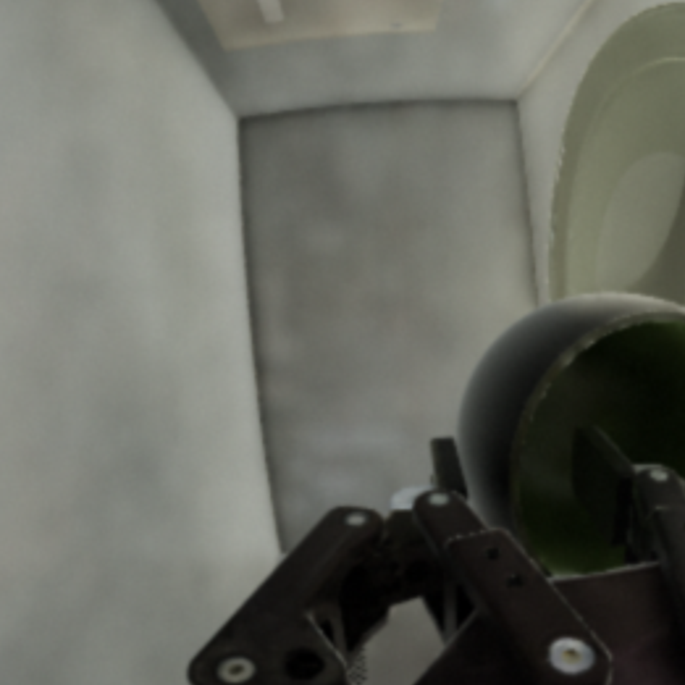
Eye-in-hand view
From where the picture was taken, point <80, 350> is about 6 inches away.
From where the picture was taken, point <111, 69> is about 7 inches away.
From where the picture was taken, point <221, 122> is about 14 inches away.
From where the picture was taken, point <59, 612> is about 5 inches away.
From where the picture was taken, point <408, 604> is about 13 inches away.
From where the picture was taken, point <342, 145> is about 16 inches away.
